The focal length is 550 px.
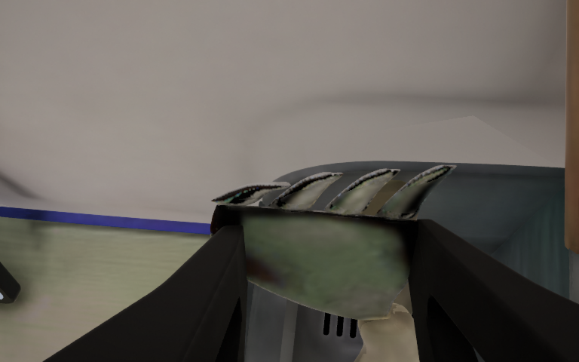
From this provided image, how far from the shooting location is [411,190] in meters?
0.089

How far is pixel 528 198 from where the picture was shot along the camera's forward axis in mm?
152

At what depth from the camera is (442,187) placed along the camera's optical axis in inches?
5.92

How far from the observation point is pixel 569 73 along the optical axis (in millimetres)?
102

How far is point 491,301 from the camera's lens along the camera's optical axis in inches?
2.62

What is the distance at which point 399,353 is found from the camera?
135 mm

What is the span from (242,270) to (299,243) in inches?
0.49

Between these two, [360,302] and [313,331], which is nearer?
[360,302]

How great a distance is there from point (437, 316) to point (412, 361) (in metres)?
0.053

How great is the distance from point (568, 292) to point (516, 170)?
0.104ft

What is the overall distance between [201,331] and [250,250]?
42mm

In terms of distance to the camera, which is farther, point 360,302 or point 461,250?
point 360,302

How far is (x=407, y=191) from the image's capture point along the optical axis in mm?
90

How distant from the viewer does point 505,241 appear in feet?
0.628

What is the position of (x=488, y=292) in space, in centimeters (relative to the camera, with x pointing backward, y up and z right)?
(-6.7, -1.4, 2.4)

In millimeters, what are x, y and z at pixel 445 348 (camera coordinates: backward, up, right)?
(-90, -27, 25)
